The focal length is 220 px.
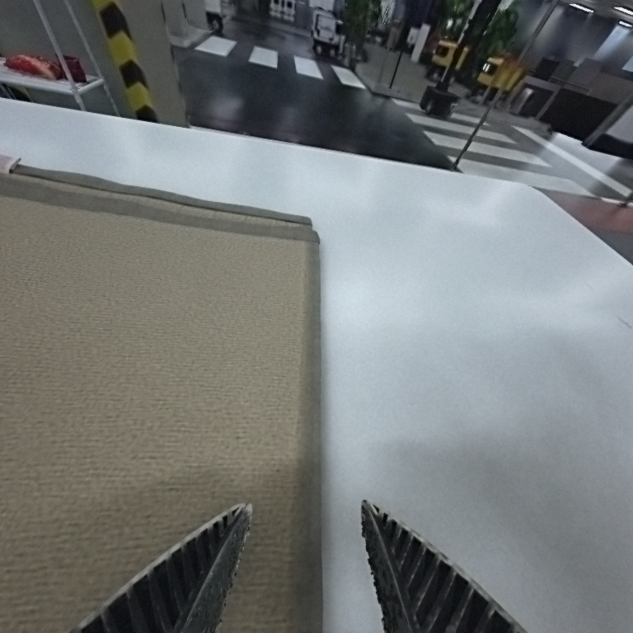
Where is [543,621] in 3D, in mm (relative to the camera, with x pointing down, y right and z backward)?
(134, 100, -98)

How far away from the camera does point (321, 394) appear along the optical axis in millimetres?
137

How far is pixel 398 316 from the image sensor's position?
0.18 meters

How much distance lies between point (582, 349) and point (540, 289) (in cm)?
7.0

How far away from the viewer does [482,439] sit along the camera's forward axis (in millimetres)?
139

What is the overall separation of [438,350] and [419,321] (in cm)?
2.7

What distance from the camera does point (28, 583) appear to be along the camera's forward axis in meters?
0.07

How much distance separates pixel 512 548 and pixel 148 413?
0.620ft

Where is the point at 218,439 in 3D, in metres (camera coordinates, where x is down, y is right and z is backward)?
(0.058, -0.046, -0.106)

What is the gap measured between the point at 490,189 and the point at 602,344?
0.30 metres

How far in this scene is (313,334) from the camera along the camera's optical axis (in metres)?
0.15

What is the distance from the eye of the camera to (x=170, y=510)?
9.0cm

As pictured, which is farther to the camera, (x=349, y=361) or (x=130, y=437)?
(x=349, y=361)

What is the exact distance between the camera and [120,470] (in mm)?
92

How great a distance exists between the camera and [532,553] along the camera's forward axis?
11.1cm

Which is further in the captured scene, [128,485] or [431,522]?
[431,522]

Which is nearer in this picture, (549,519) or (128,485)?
(128,485)
